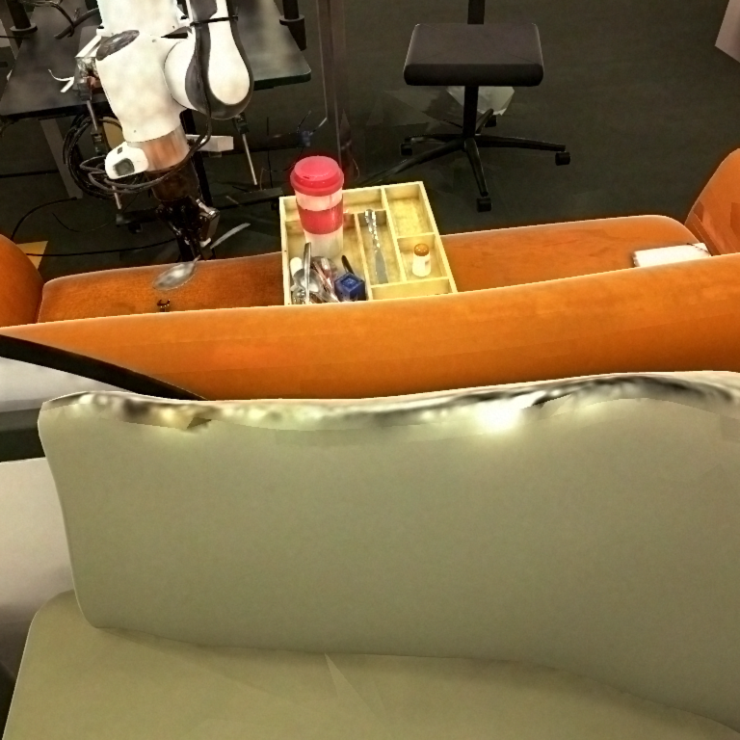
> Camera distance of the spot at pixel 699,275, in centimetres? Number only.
74.5
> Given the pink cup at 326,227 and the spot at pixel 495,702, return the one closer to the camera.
spot at pixel 495,702
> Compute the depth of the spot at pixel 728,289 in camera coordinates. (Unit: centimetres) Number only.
73.1
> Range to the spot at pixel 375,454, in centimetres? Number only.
50.9
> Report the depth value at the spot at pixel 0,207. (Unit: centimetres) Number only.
261.5
